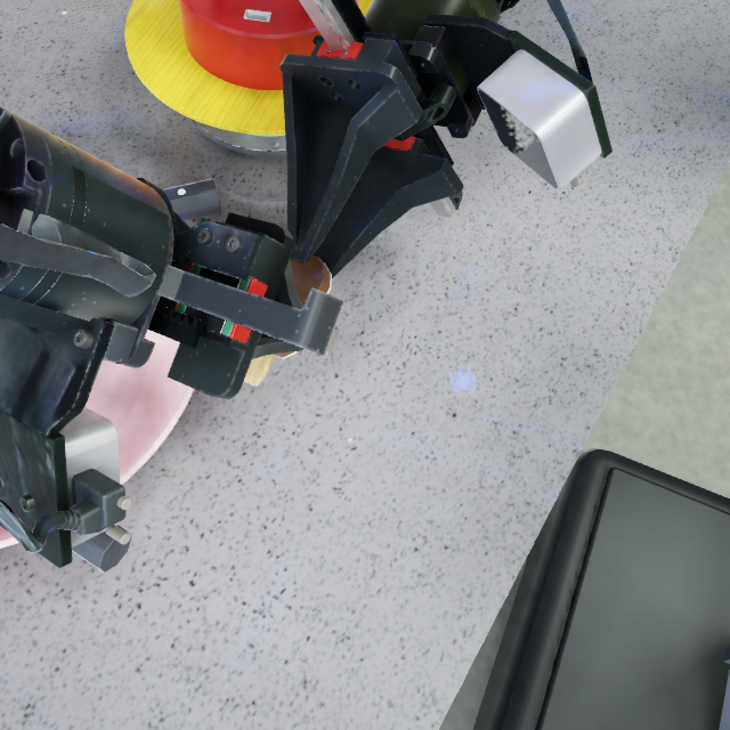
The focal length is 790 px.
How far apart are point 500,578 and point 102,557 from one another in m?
0.183

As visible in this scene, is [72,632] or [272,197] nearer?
[72,632]

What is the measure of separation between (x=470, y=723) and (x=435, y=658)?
2.687 ft

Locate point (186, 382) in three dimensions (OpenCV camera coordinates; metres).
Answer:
(-0.061, 0.006, 0.268)

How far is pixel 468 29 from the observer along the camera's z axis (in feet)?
1.064

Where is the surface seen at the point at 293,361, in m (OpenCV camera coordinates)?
(-0.039, -0.002, 0.430)

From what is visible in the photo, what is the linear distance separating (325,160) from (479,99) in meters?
0.082

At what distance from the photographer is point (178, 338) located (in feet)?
0.841

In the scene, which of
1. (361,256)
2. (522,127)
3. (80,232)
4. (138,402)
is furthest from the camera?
(361,256)

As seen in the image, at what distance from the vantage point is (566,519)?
99.1 centimetres

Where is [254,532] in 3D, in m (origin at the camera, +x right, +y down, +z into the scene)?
(-0.053, 0.081, 0.382)

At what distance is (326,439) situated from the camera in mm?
409

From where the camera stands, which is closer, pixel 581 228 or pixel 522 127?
pixel 522 127

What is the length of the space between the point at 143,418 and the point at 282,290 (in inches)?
5.36

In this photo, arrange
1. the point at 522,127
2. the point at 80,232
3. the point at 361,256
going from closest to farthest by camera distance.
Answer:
the point at 80,232 → the point at 522,127 → the point at 361,256

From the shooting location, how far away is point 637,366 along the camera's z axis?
1.389 meters

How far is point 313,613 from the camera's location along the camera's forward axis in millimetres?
366

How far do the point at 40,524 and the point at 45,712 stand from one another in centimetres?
15.3

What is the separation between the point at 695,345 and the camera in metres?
1.420

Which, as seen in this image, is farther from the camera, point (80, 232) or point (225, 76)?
point (225, 76)

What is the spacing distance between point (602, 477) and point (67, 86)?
77.6cm

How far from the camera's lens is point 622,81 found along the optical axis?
55.9 cm

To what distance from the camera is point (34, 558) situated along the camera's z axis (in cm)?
36.9
